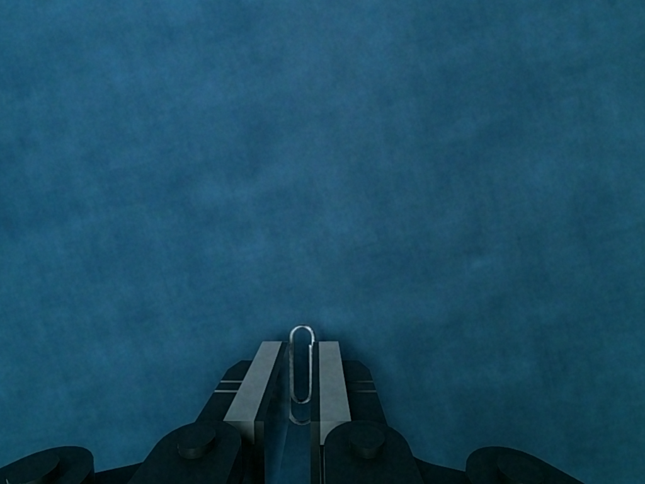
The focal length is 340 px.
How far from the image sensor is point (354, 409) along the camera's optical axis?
0.214 feet

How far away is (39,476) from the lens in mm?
41

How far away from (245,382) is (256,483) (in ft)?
0.056

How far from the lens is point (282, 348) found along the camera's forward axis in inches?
3.30

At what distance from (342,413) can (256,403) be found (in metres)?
0.015

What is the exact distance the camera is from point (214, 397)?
7.0 cm

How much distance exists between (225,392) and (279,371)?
1.2cm

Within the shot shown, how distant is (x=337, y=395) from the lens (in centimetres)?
6.3

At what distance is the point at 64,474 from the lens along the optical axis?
43 millimetres

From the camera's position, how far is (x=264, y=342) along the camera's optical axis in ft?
0.288

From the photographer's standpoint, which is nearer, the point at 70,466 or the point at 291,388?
the point at 70,466

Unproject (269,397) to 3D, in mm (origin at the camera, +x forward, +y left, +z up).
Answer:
(62, 10, -28)

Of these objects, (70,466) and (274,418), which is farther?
(274,418)

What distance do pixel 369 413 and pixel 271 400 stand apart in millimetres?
18

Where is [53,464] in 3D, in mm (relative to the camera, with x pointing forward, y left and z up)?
(43, 34, -28)

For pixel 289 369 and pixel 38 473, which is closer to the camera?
pixel 38 473

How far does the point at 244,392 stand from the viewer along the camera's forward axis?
0.210ft
